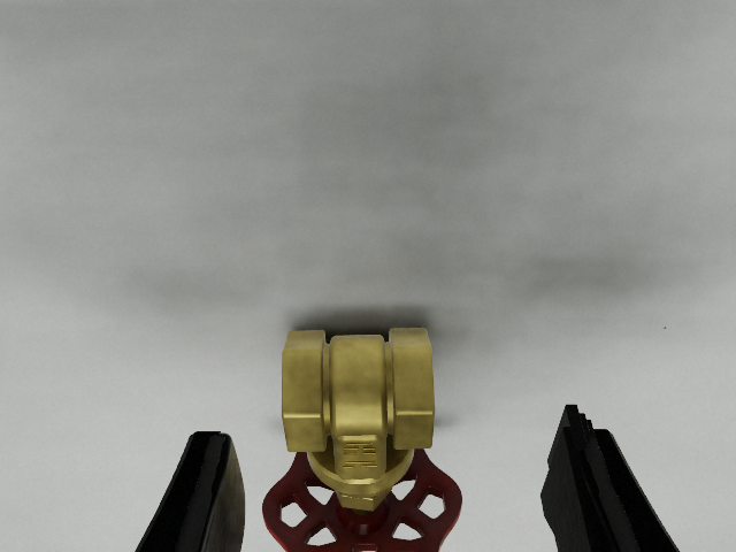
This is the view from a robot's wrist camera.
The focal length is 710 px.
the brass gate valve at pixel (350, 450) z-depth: 15.0 centimetres
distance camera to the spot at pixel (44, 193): 11.9 centimetres
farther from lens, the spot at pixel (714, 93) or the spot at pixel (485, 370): the spot at pixel (485, 370)
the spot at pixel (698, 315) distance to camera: 16.0 centimetres
